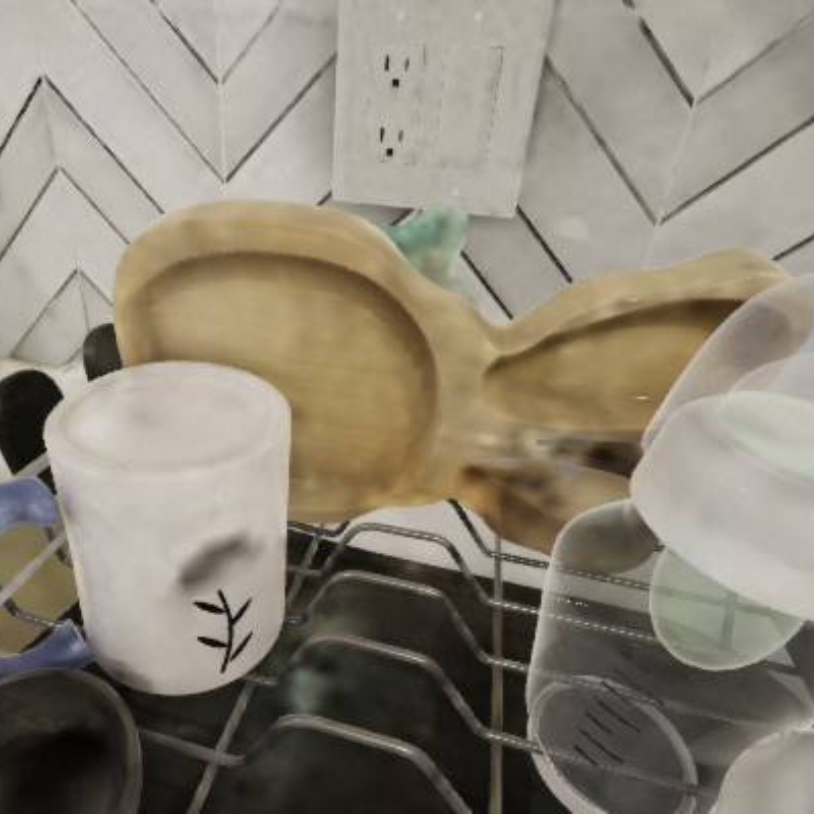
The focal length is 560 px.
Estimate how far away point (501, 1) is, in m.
0.321
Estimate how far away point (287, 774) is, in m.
0.230
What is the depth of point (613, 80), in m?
0.327
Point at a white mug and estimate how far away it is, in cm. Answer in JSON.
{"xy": [198, 491], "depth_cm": 16.6}
